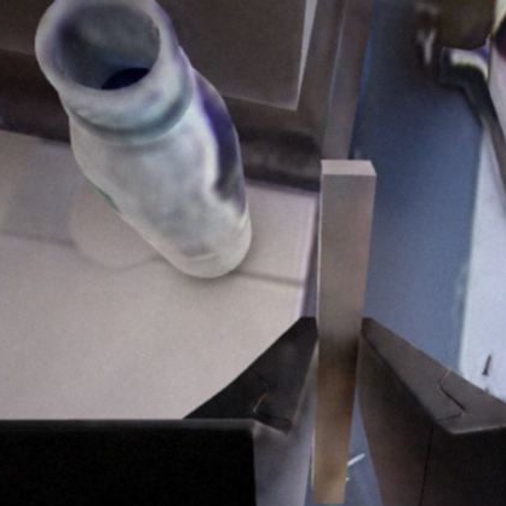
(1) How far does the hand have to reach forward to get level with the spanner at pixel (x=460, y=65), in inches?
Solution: Around 11.4 inches.
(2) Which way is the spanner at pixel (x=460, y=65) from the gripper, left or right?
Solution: Right.
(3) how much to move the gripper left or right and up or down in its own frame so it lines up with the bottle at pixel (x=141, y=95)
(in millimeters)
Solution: 49 millimeters left, 56 millimeters up.
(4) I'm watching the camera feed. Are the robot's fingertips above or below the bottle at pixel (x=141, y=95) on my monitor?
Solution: Below.
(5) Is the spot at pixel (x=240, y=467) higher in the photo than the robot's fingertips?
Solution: No.
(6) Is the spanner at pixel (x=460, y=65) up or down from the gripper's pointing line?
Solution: Up.
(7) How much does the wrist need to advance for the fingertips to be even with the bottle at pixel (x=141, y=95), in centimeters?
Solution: Around 3.2 centimeters.
